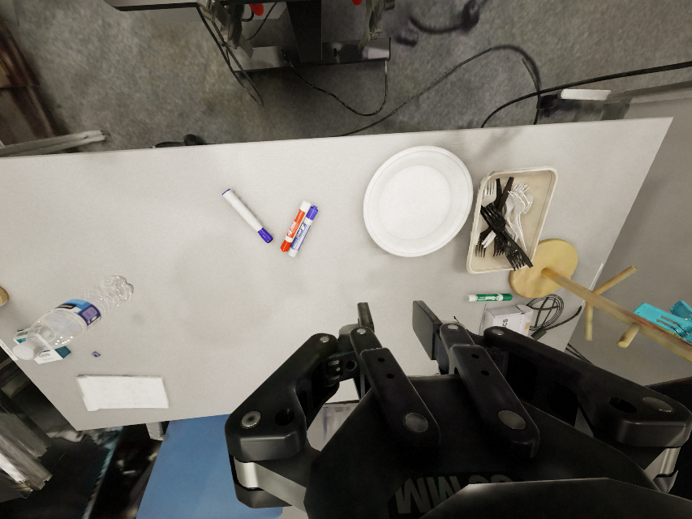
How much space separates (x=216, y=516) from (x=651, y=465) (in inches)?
45.92

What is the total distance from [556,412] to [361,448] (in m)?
0.082

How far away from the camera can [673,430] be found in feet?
0.219

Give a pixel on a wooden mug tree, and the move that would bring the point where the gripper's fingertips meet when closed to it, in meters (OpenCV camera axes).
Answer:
[555,270], offset (0.495, -0.012, 0.443)

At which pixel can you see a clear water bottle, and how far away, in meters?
(56, 326), 0.392 meters

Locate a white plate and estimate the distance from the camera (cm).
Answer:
[434,190], 50.9 cm

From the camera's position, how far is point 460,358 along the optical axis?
0.299ft

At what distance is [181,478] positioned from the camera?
81.5 cm

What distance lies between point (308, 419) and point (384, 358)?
0.041m

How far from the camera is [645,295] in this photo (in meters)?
0.999

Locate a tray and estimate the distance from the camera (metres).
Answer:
[535, 176], 0.497 metres

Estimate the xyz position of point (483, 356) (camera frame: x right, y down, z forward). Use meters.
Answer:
(0.052, 0.036, 0.091)

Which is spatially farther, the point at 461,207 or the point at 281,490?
the point at 461,207

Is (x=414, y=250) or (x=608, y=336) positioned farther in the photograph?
(x=608, y=336)

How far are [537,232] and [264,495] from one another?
0.641 m

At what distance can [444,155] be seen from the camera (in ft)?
1.494

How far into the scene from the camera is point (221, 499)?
31.91 inches

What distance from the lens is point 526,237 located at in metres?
0.547

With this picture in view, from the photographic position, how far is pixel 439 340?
123mm

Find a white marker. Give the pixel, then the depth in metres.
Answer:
[237, 203], 0.471 metres

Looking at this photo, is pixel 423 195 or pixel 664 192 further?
pixel 664 192

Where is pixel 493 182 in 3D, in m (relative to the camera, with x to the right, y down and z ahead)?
(0.312, -0.162, 0.511)
